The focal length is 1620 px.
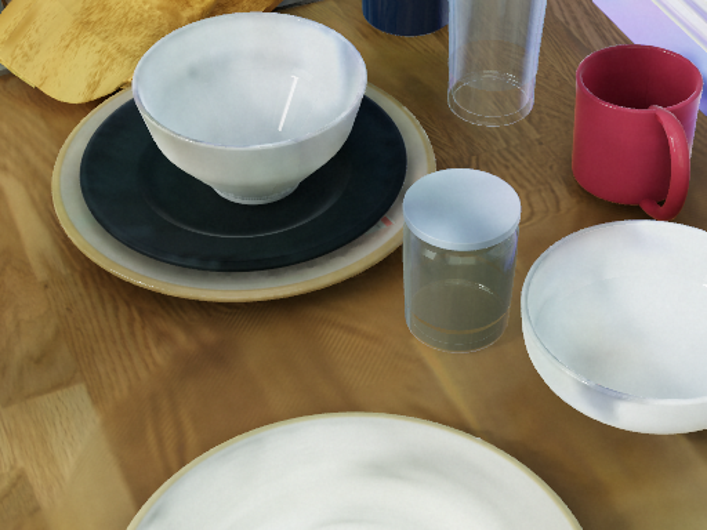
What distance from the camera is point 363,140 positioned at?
3.670 feet

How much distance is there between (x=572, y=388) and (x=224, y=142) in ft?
1.122

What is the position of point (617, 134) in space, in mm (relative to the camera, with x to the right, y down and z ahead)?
(173, -85, 1058)

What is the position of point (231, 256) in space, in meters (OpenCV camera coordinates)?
(-0.077, -0.006, 1.025)

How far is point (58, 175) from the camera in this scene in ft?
3.581

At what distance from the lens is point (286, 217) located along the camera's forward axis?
1.077 m

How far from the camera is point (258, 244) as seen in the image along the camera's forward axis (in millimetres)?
1038

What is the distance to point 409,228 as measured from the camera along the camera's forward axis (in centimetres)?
94.9

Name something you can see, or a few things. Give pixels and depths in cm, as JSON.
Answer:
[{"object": "white bowl", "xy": [247, 89], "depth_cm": 112.5}, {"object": "red mug", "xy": [652, 108], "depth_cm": 104.7}, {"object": "tall clear glass", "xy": [495, 76], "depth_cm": 113.5}, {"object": "short clear container", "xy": [437, 309], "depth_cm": 97.2}]

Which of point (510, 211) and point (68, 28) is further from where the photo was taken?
point (68, 28)

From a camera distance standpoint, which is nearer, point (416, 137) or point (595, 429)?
point (595, 429)

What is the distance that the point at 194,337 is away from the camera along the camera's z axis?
101.0 centimetres

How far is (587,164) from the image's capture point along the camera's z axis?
3.579 feet

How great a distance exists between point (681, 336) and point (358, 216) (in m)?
0.220

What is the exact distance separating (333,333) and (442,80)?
0.281 metres

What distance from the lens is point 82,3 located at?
3.976ft

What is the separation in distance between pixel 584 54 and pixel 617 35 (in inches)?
1.51

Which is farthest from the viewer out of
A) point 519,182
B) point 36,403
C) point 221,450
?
point 519,182
